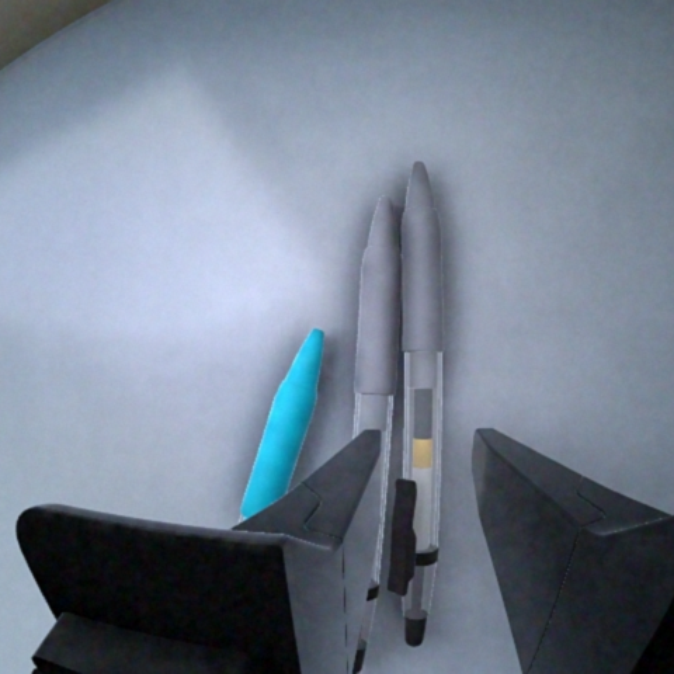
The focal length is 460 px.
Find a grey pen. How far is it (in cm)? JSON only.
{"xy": [421, 389], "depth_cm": 12.1}
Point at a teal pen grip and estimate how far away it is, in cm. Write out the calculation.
Position in the image: (282, 428)
Edge pixels: (268, 419), (307, 431)
Size in pixels = √((307 − 268)² + (431 − 419)²) = 41 px
Actual size ≈ 1.1 cm
Depth = focal length × actual size / size in pixels = 460 × 1.1 / 41 = 12.3 cm
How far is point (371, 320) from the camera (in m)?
0.12
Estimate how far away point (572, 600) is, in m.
0.05
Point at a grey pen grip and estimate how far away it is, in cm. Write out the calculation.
Position in the image: (419, 309)
Edge pixels: (401, 257), (442, 256)
Size in pixels = √((442 − 401)² + (257 − 256)²) = 41 px
Actual size ≈ 1.1 cm
Depth = focal length × actual size / size in pixels = 460 × 1.1 / 41 = 12.3 cm
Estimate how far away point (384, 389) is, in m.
0.12
